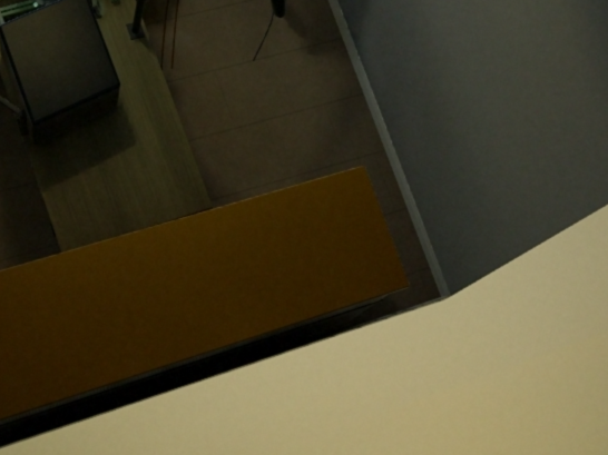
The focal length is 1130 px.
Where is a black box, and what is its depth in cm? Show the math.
Pixel: (57, 101)
Endpoints: (37, 9), (81, 124)
Apparent span = sqrt((81 - 37)^2 + (124 - 9)^2) = 123 px
Physical span: about 46.1 cm
Depth = focal length * physical span / apparent span = 1130 * 46.1 / 123 = 423.5 cm
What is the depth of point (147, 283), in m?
4.18
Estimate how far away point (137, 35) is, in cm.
454.9
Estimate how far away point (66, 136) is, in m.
4.38
